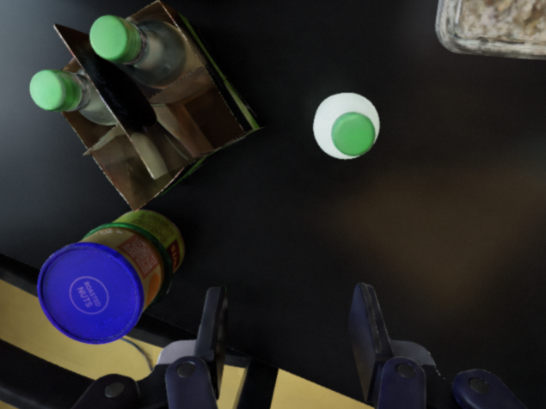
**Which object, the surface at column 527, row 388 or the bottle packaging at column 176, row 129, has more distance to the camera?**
the surface at column 527, row 388

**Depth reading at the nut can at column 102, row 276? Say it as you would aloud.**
three hundred thirty-six millimetres

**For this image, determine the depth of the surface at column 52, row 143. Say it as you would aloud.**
four hundred forty-four millimetres

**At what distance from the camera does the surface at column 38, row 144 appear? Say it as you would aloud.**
four hundred forty-six millimetres

